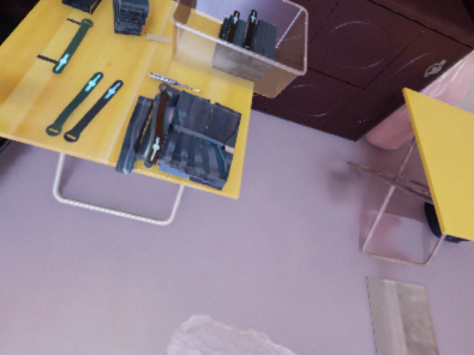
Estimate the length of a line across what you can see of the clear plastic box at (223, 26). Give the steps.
True size ≈ 36.2 cm
Endpoints: (174, 4), (306, 65)
Apparent size = √((306 - 174)² + (65 - 4)²) = 145 px
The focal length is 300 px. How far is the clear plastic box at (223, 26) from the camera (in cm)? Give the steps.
Distance = focal length × true size / apparent size = 300 × 36.2 / 145 = 74.9 cm
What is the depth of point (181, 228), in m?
1.124
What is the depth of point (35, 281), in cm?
89.5
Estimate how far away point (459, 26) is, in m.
1.084
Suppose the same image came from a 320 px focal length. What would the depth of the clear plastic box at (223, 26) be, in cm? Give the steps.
Distance = focal length × true size / apparent size = 320 × 36.2 / 145 = 79.9 cm
